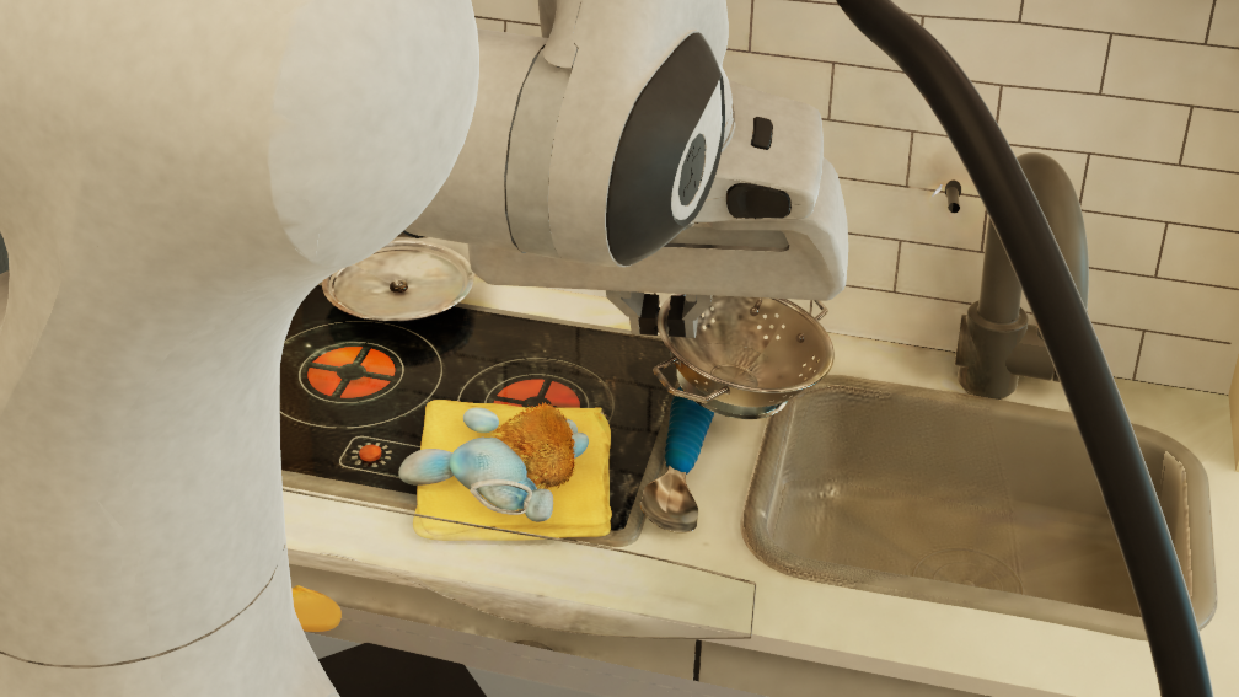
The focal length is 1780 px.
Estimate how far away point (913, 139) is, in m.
1.03
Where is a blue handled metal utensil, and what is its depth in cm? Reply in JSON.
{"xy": [666, 493], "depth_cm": 96.6}
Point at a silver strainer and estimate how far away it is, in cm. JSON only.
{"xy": [762, 385], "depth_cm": 99.9}
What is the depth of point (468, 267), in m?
1.13
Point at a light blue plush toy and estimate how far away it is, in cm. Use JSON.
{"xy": [537, 435], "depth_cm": 94.7}
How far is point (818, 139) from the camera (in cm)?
88.3
